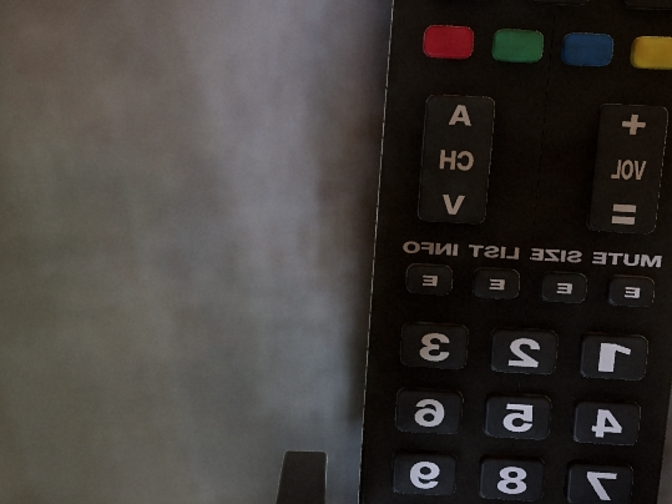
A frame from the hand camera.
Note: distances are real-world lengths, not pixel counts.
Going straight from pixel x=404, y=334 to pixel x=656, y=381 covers 1.6 inches.
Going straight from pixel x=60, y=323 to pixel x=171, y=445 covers 1.2 inches.
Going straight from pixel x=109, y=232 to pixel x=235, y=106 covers 1.3 inches.
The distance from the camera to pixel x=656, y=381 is 6.1 inches.
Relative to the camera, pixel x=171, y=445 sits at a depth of 7.3 inches.
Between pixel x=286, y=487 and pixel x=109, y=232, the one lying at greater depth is pixel x=109, y=232.
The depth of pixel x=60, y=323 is 7.1 inches.
